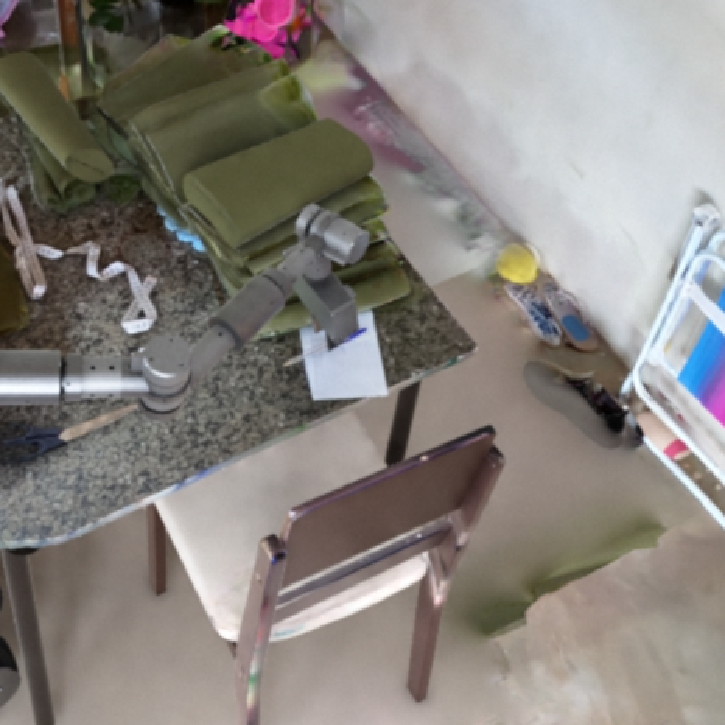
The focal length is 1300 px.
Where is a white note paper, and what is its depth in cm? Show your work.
Position in the image: (339, 374)
Edge pixels: (306, 366), (379, 352)
Span in the image = √((379 − 306)² + (366 − 352)²) = 74 px
Actual span ≈ 12.5 cm
Depth = focal length × actual span / span in the image = 1300 × 12.5 / 74 = 219.6 cm
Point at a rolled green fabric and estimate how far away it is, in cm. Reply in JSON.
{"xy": [17, 73], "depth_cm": 235.2}
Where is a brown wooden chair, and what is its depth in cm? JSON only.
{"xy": [349, 526], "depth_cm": 186.8}
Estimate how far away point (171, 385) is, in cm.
160.5
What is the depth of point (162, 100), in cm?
239.2
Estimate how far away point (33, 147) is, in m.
2.376
